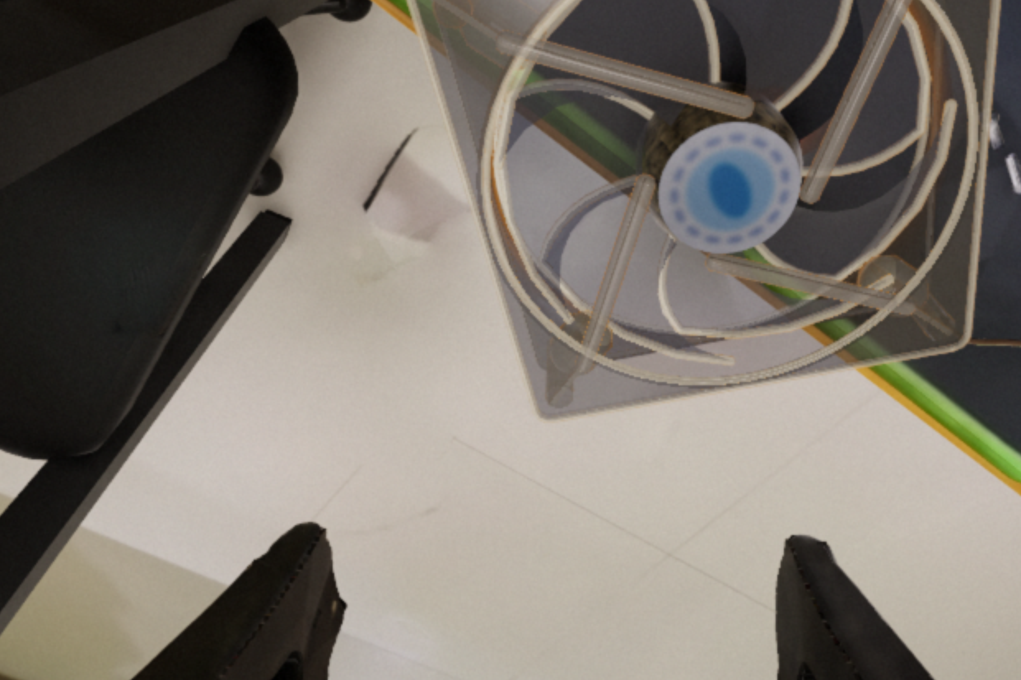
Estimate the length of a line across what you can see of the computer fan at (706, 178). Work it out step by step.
Actual span ~ 12.1 cm
Endpoints: (474, 220), (989, 127)
Span in pixels = sqrt((989 - 474)**2 + (220 - 127)**2) = 523 px
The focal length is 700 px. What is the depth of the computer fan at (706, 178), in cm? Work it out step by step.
Depth = focal length * actual span / span in pixels = 700 * 12.1 / 523 = 16.2 cm
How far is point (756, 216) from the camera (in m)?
0.170
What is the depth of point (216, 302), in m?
0.864
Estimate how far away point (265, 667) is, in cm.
7.5
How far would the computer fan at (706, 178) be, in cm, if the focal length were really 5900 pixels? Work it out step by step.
Depth = focal length * actual span / span in pixels = 5900 * 12.1 / 523 = 136.5 cm
